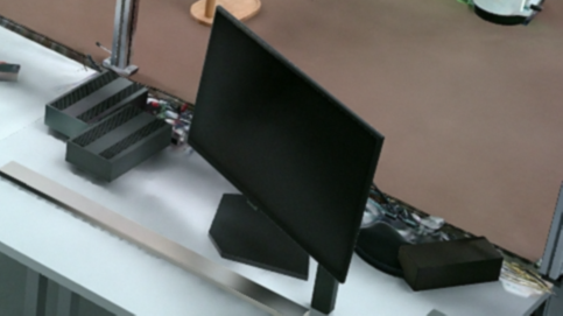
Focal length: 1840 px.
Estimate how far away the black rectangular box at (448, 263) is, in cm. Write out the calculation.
Actual size ≈ 21.3 cm
Edge pixels: (402, 269), (503, 256)
Apparent size = √((503 − 402)² + (269 − 256)²) = 102 px
Distance from the camera = focal length × actual size / apparent size = 1840 × 21.3 / 102 = 384.2 cm
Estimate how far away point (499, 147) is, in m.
4.312
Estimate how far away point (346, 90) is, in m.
4.467
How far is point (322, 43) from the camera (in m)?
4.659
